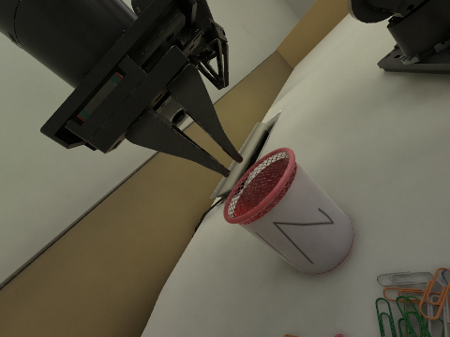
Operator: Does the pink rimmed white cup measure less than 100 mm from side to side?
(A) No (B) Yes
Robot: B
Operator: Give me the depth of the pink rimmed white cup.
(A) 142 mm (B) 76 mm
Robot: A
